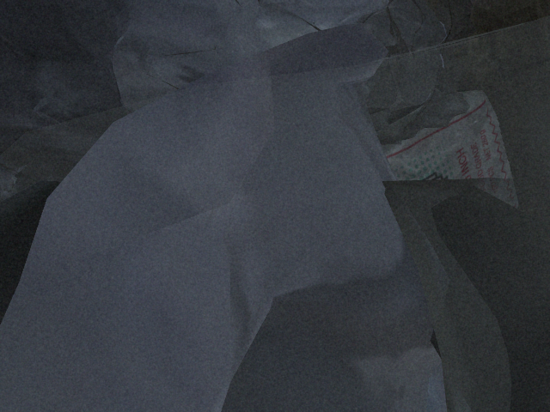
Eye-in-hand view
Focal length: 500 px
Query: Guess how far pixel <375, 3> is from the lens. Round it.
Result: approximately 23 cm
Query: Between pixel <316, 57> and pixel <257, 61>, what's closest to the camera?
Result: pixel <257, 61>
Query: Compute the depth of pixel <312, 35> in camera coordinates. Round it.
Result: approximately 6 cm
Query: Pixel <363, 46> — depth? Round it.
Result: approximately 8 cm
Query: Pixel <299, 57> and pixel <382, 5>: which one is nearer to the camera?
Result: pixel <299, 57>
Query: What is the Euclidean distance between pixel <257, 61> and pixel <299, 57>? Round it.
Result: approximately 2 cm
